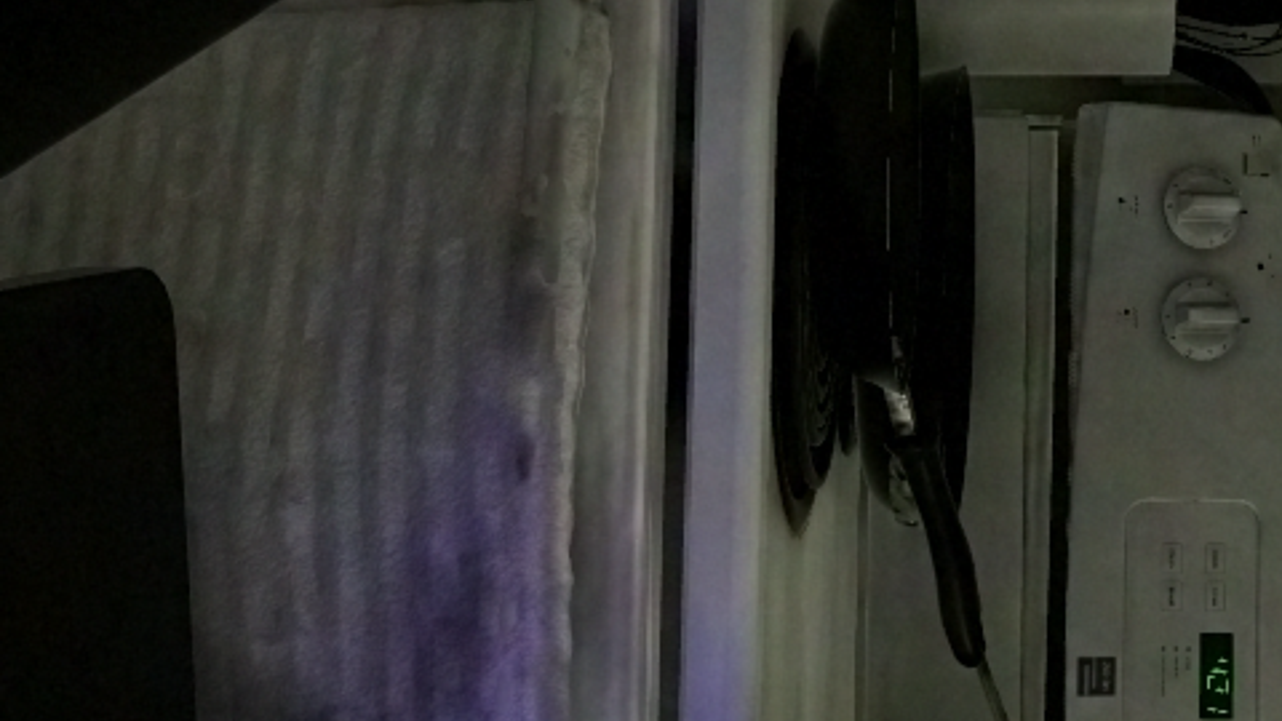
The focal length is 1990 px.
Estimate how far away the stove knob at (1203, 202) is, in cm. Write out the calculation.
Real size ≈ 5.5 cm
Opposite edges: (1203, 165), (1203, 248)
Apparent size = 248 − 165 = 83 px
Depth = focal length × real size / apparent size = 1990 × 5.5 / 83 = 131.9 cm
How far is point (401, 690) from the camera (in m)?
0.702
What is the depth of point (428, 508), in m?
0.705
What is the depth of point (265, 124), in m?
0.754
